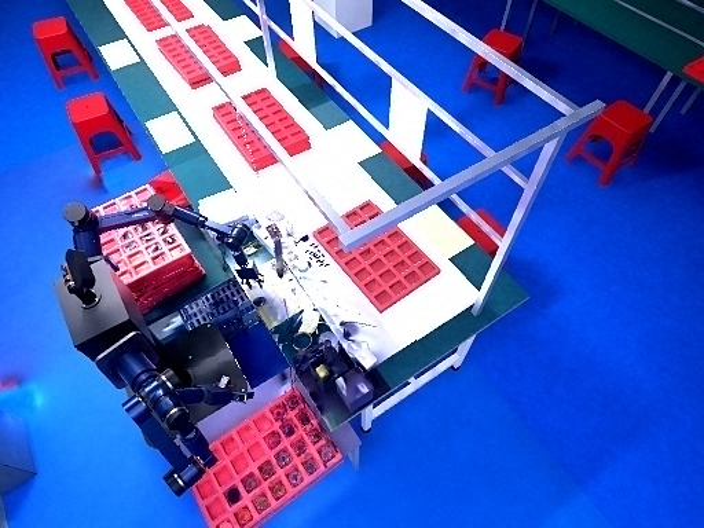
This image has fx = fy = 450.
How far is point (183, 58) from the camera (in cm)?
289.9
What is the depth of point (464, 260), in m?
2.206
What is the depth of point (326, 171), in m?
2.442
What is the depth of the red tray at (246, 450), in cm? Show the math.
True span ~ 35.0 cm
Edge pixels: (233, 429), (284, 503)
Span in the image = sqrt((284 - 233)**2 + (503 - 429)**2) = 90 px
Distance from the camera = focal length * true span / span in the image = 450 * 35.0 / 90 = 175.0 cm
